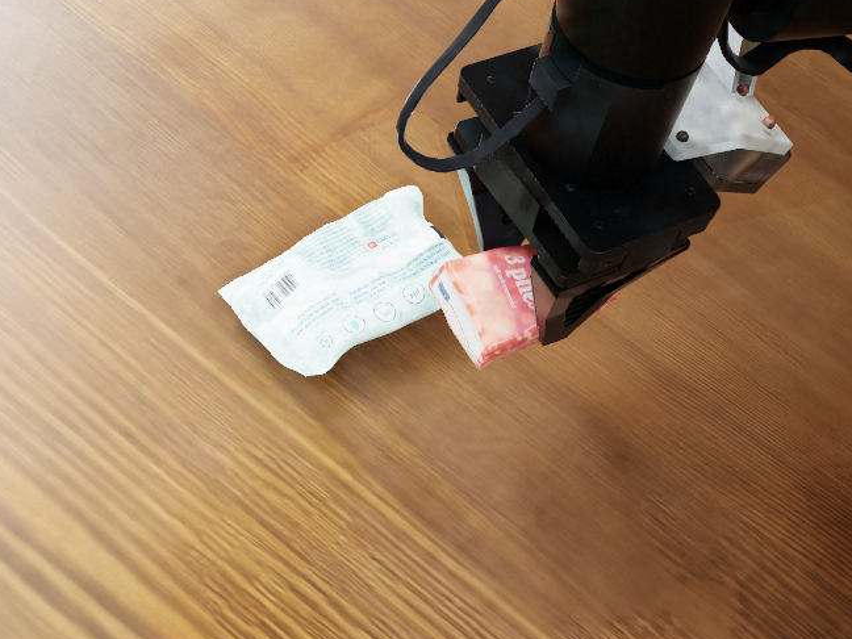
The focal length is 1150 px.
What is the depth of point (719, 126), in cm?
46.0
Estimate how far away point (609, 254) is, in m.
0.431
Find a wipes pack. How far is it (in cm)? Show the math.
Pixel: (343, 258)
Edge pixels: (256, 336), (442, 234)
Apparent size = sqrt((442 - 256)**2 + (336 - 234)**2) = 212 px
True size ~ 11.4 cm
Depth = focal length * true size / apparent size = 1150 * 11.4 / 212 = 61.8 cm
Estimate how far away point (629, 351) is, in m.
0.641
